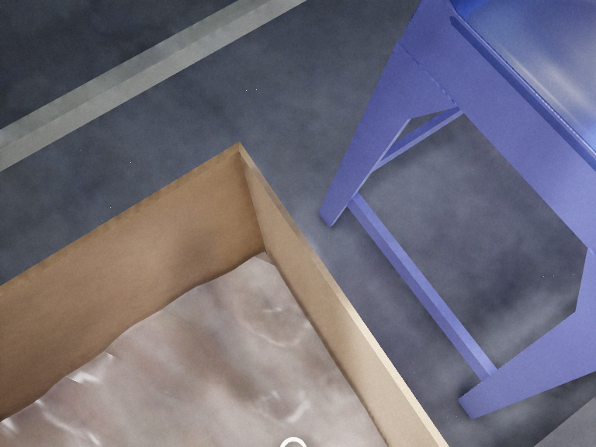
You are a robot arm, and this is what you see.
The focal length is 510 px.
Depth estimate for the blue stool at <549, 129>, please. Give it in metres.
0.329 metres

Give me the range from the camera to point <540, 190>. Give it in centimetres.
36.4 centimetres

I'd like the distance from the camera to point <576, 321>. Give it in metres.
0.402 metres

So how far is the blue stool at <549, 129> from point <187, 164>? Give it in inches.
24.8 inches

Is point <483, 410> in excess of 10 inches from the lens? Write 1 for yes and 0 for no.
1

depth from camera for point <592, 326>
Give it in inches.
15.3 inches

